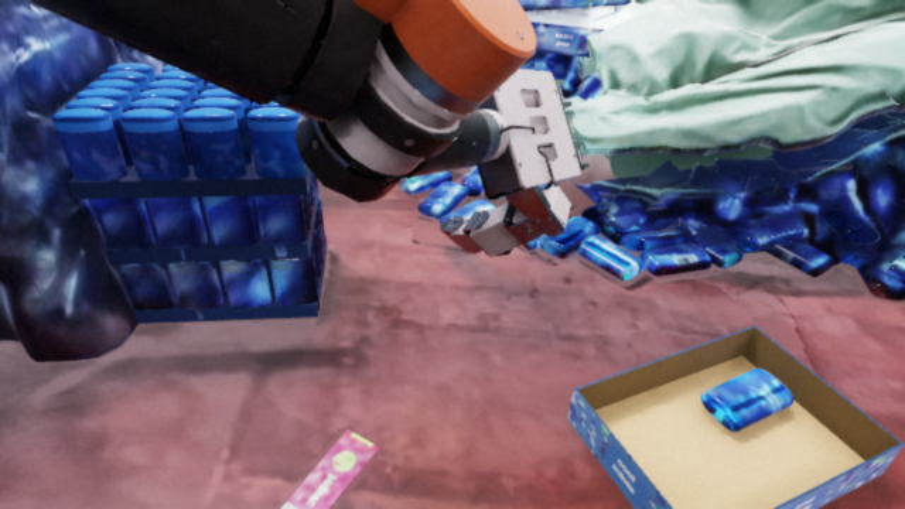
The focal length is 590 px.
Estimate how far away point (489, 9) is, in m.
0.28
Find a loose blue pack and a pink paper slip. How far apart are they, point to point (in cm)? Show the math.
Loose blue pack: pixel (741, 399), depth ≈ 43.4 cm
Pink paper slip: pixel (337, 463), depth ≈ 39.8 cm
Offset across the image ≈ 29.4 cm
Depth offset = 43.4 − 39.8 = 3.6 cm
Straight-line distance = √(offset across the image² + depth offset²) = √(29.4² + 3.6²) = 29.6 cm
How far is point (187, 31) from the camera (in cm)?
23.6
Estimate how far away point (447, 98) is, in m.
0.29
